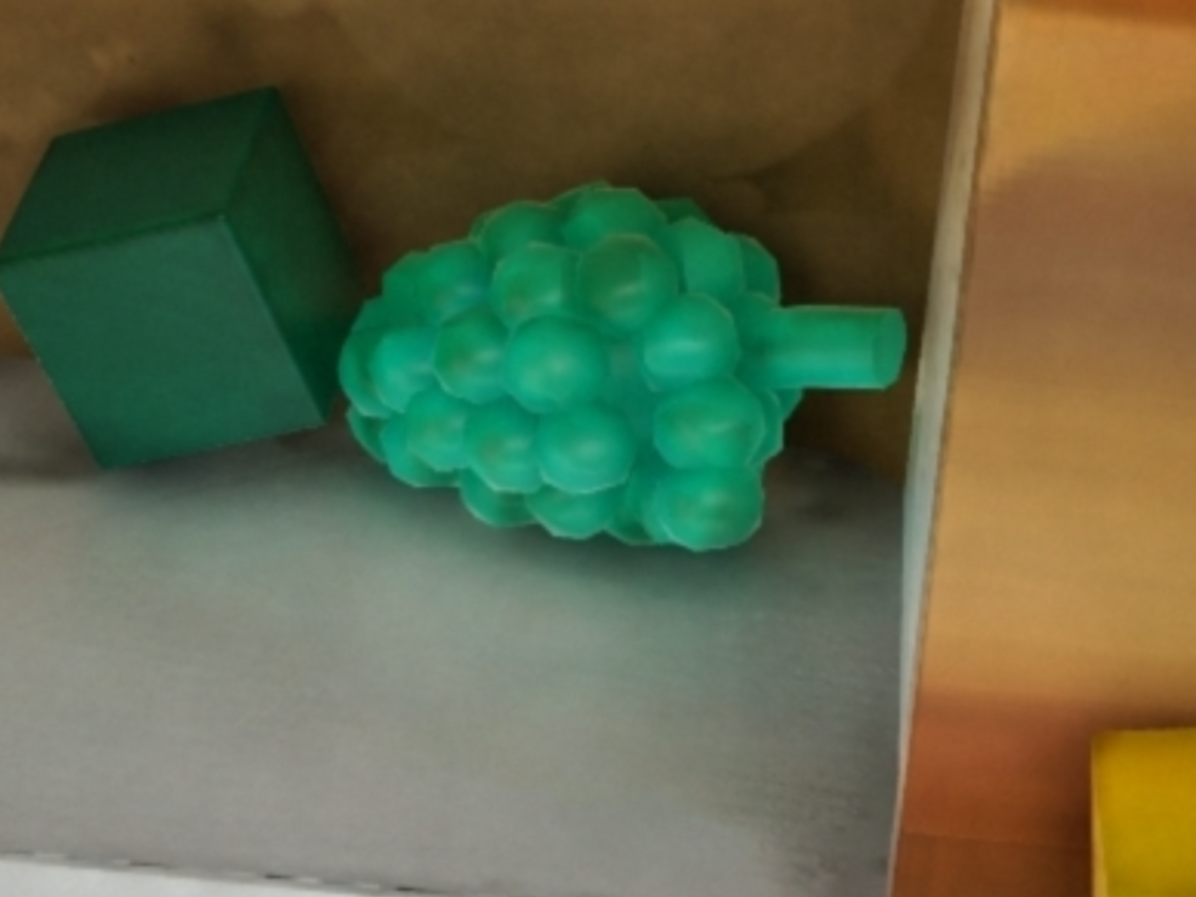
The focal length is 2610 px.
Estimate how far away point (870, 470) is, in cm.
32.9
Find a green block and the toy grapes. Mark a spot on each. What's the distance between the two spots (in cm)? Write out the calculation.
Green block: pixel (127, 263), depth: about 28.6 cm
Toy grapes: pixel (537, 377), depth: about 28.4 cm
Gap in the image plane: about 4.7 cm
Depth gap = 28.6 - 28.4 = 0.2 cm
Distance = sqrt(gap in the image plane^2 + depth gap^2) = sqrt(4.7^2 + 0.2^2) = 4.7 cm
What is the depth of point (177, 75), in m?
0.30
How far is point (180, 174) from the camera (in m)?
0.29
